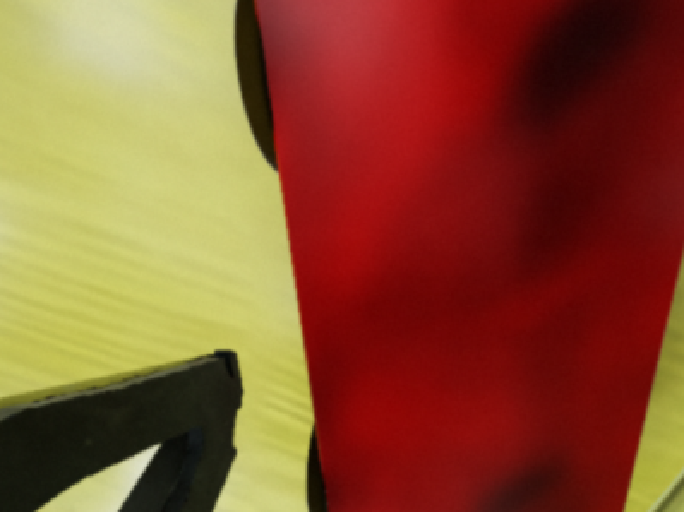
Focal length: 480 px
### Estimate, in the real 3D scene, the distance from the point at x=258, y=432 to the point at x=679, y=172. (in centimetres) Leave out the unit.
14.9

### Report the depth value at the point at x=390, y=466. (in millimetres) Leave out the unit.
115

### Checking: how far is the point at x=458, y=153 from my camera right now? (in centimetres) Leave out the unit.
8.6

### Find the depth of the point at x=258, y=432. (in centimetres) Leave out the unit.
16.9

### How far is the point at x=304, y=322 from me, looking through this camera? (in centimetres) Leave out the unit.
10.6

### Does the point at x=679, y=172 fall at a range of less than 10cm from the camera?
yes

